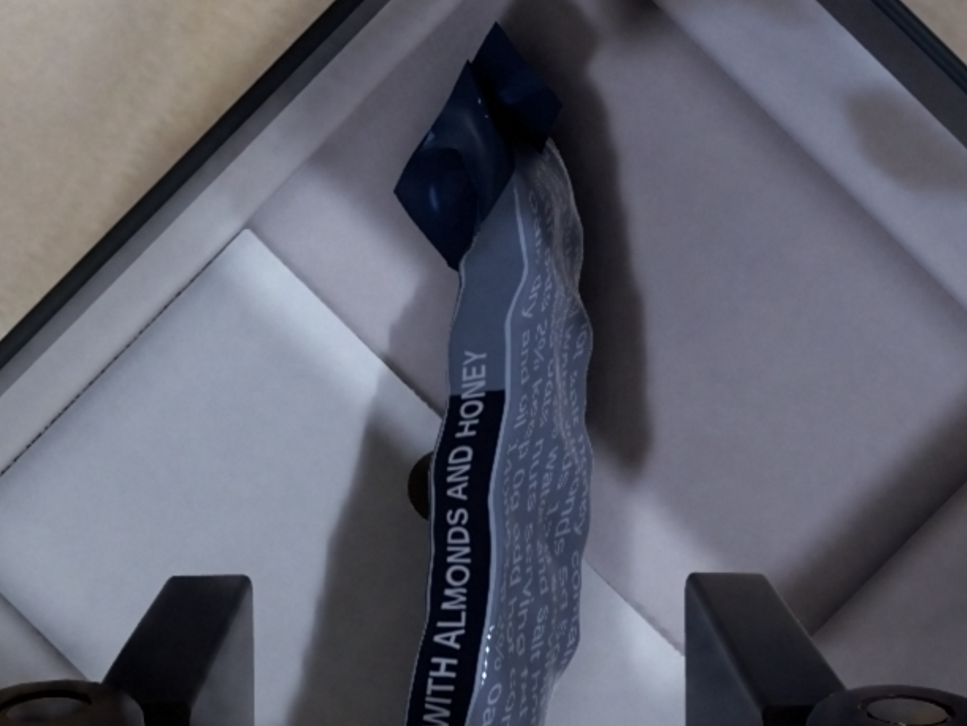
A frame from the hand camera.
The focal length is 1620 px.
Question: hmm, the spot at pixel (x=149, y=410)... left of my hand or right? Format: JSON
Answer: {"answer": "left"}

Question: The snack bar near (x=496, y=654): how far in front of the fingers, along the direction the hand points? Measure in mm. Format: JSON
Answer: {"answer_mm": 65}

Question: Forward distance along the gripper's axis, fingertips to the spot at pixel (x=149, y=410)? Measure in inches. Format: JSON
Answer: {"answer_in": 4.9}

